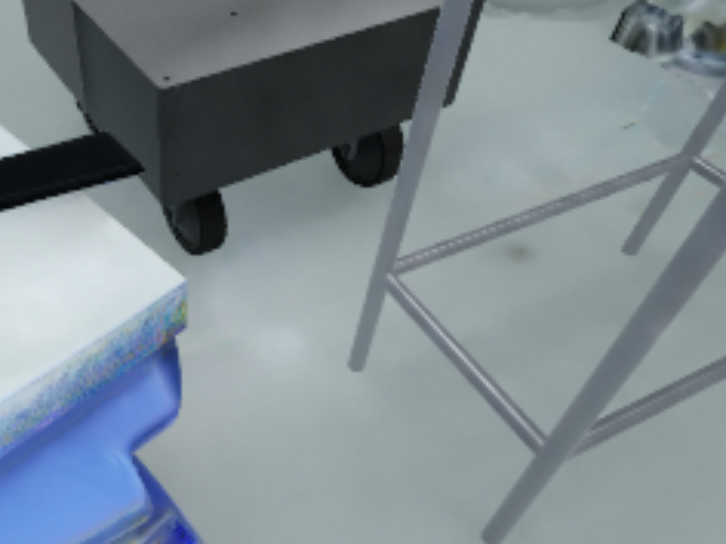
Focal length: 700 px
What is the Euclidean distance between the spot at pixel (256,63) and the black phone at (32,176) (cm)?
42.7 cm
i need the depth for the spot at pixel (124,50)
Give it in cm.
87.5 cm
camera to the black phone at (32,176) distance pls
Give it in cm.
54.2 cm
